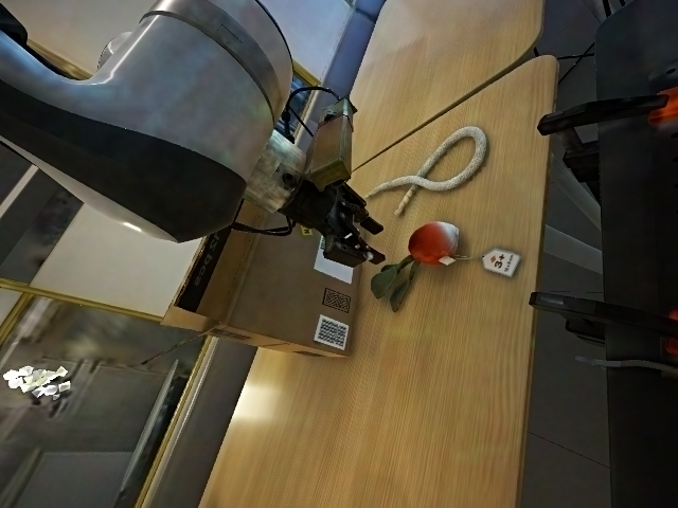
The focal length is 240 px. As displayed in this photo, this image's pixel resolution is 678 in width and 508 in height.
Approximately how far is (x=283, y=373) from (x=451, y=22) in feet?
3.786

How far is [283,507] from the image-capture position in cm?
48.0

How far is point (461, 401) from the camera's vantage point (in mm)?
295

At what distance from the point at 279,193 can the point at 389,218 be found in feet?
1.191

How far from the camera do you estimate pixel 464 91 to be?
53.0 centimetres

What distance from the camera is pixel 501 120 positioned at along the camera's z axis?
1.362 feet

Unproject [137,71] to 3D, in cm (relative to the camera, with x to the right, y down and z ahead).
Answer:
(-10.3, -9.4, 12.1)

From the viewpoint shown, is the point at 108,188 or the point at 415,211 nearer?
the point at 108,188

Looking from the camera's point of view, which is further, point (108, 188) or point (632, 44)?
point (632, 44)

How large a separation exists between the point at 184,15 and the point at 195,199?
103 mm

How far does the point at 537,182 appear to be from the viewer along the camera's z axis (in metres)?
0.324

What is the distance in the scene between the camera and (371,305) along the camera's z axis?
0.503 meters

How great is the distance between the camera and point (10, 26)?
10.2 centimetres

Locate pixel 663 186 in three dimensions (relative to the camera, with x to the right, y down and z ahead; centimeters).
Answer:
(27.2, -5.6, 19.9)

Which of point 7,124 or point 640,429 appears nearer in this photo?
point 7,124

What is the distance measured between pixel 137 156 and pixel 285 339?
14.69 inches

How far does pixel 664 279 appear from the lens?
180mm
